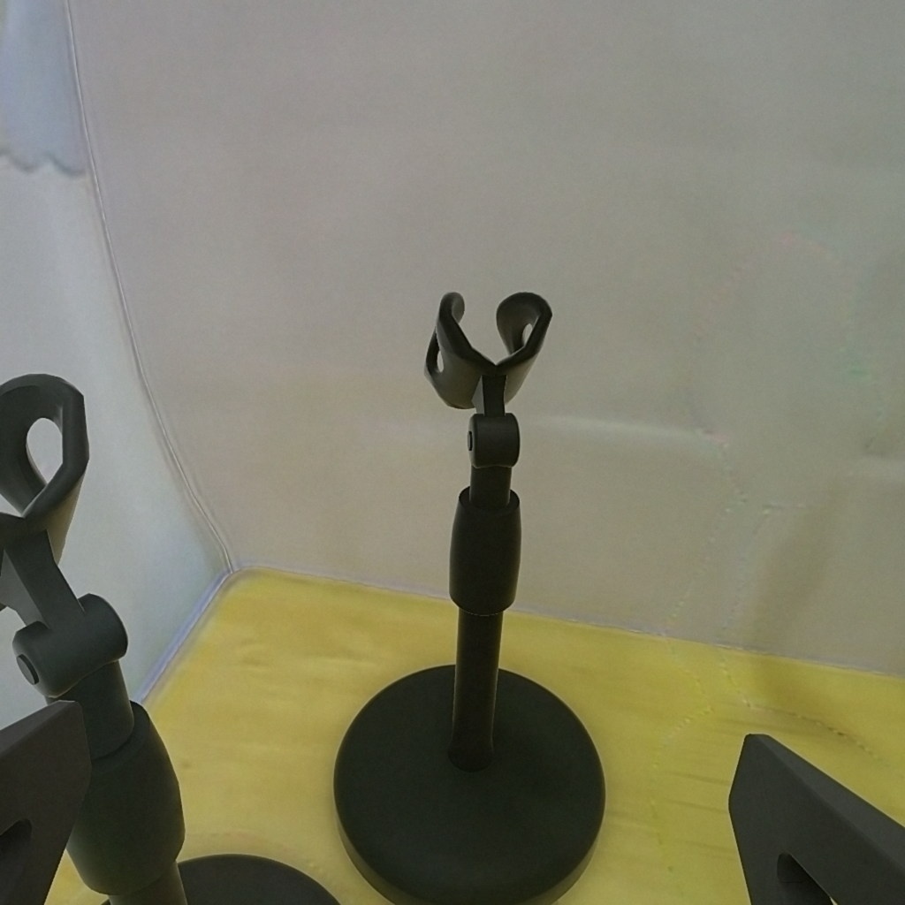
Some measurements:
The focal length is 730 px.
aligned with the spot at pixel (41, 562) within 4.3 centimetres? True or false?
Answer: False.
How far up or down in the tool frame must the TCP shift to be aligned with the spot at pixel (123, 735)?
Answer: Down 2.9 centimetres.
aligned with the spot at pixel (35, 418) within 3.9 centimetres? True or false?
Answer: False.
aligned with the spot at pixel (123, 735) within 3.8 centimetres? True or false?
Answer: False.
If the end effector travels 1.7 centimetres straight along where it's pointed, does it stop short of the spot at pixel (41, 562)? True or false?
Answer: True.
